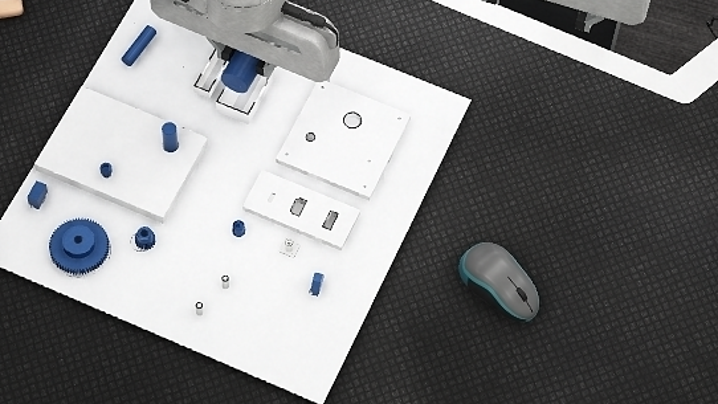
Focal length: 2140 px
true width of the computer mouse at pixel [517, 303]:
0.05 m.
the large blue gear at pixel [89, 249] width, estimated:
0.06 m.
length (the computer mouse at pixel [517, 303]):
0.09 m.
